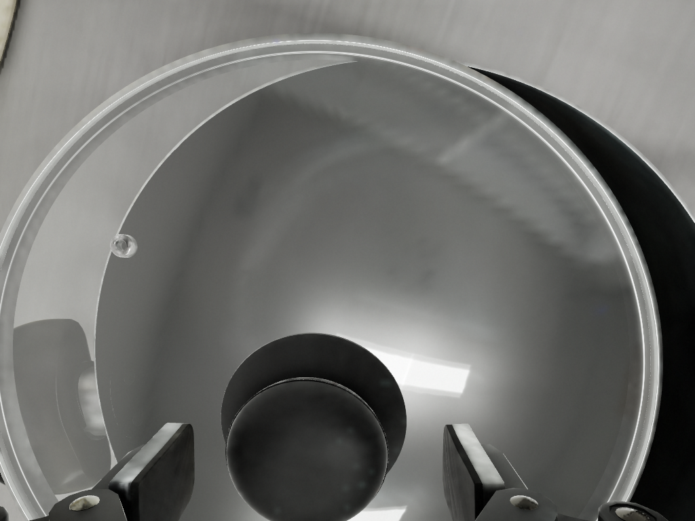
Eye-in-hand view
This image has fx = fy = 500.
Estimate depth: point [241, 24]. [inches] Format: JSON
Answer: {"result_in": 11.2}
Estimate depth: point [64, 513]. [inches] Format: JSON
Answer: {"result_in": 3.7}
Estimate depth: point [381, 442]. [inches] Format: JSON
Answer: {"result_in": 5.4}
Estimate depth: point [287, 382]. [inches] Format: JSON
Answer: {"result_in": 5.4}
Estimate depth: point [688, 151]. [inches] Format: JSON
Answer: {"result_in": 9.6}
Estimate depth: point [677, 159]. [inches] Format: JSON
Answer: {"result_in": 9.7}
